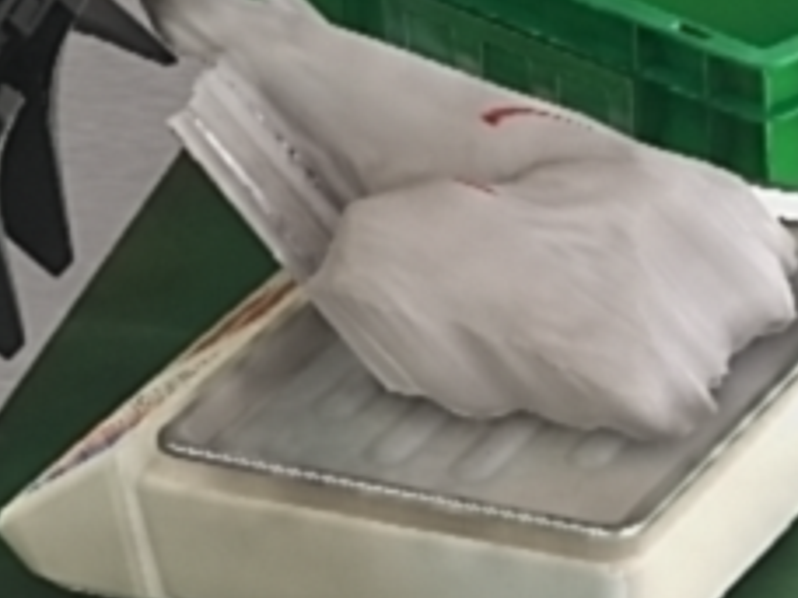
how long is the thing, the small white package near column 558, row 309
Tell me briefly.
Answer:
Around 0.9 feet long.
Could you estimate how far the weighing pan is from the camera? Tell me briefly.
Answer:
9.7 feet or so.
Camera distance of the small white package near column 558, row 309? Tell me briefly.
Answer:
The camera is 9.5 feet from the small white package near column 558, row 309.
